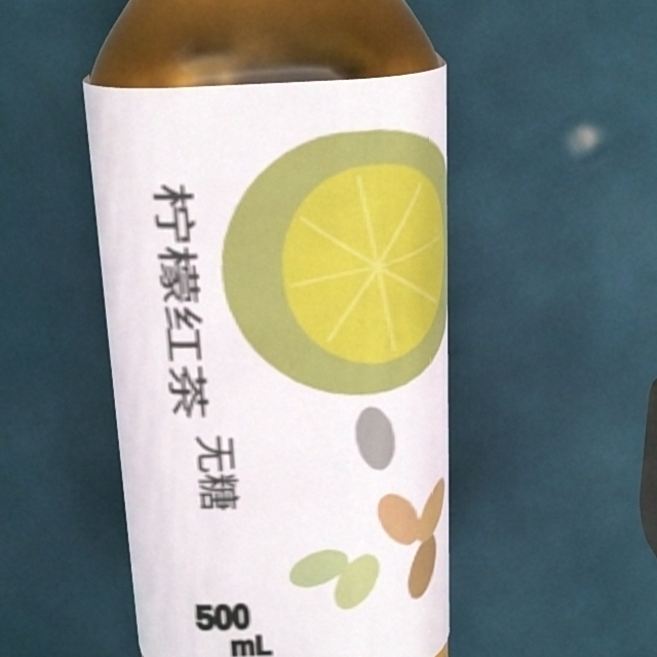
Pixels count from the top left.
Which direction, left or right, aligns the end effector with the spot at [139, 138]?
left
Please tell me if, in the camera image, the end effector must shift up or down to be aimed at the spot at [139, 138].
up
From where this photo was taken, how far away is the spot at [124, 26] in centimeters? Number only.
19.5
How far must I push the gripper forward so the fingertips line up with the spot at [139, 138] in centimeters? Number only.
4.6
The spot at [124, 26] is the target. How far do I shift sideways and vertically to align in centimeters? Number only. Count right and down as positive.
[-2.7, -4.5]
